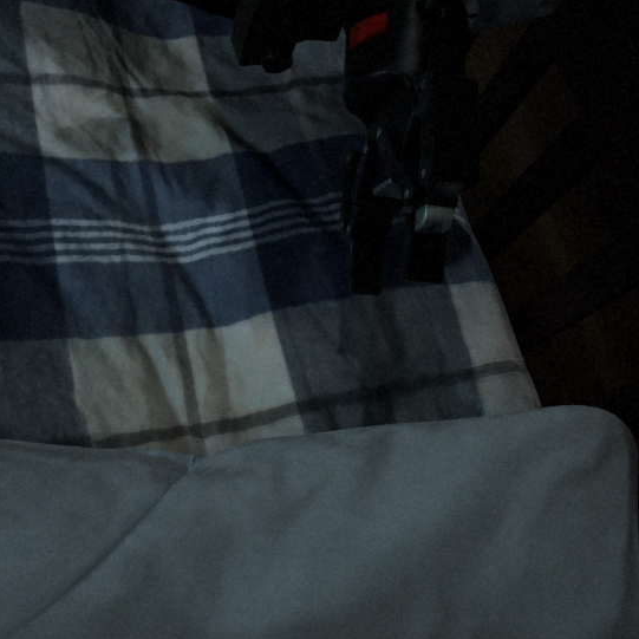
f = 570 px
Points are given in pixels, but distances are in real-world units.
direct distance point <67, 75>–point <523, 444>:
46.7 cm
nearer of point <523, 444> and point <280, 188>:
Point <523, 444>
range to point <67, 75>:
48.9 cm
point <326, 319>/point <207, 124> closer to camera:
Point <326, 319>
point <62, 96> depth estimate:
48.5 cm
